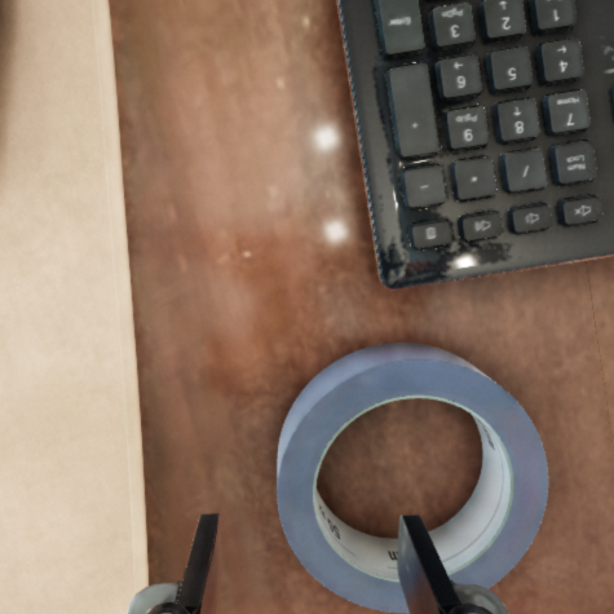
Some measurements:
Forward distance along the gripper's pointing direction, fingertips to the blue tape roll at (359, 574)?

1.3 in

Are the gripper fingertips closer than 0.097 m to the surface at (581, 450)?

no

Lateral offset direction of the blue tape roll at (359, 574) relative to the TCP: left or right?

right

